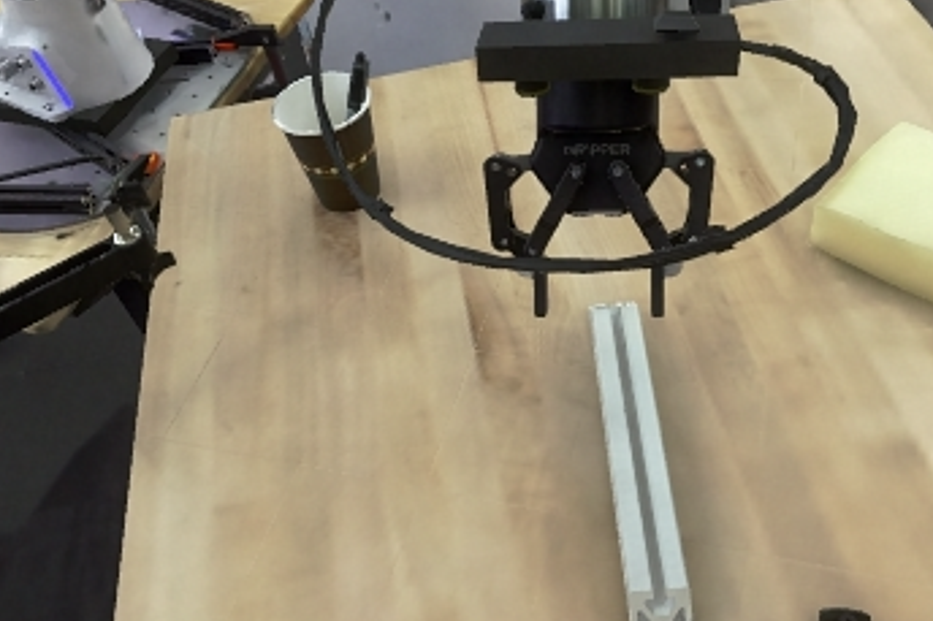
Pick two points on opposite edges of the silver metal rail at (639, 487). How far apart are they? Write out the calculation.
Actual size ≈ 3.8 cm
Edges: (613, 491), (669, 483)
Size in pixels = √((669 − 613)² + (491 − 483)²) = 57 px
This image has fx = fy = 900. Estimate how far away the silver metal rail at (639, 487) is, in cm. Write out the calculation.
Depth = focal length × actual size ÷ size in pixels = 900 × 3.8 ÷ 57 = 60.0 cm
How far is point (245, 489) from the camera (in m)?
0.671
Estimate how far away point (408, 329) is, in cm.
75.3
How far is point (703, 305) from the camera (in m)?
0.736
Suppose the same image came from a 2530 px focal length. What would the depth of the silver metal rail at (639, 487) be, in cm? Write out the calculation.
Depth = focal length × actual size ÷ size in pixels = 2530 × 3.8 ÷ 57 = 168.7 cm
